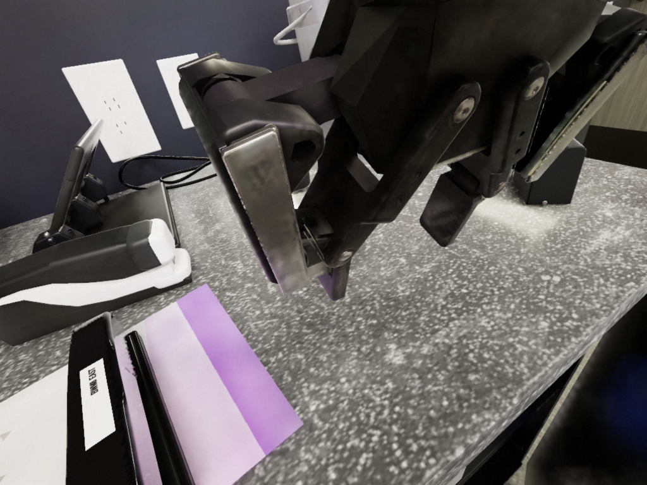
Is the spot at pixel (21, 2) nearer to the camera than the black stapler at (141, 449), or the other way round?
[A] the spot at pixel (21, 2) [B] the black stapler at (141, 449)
[B]
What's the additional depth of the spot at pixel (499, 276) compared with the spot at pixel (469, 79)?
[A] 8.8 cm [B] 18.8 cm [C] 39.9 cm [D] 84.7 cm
[B]
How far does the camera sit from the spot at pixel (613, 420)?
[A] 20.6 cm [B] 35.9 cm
[B]
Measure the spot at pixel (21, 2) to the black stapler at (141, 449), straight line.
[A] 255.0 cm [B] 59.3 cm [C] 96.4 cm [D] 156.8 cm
[B]
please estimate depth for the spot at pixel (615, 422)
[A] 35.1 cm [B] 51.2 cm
[A]
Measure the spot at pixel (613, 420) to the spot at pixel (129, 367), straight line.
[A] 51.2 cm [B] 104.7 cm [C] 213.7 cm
[A]
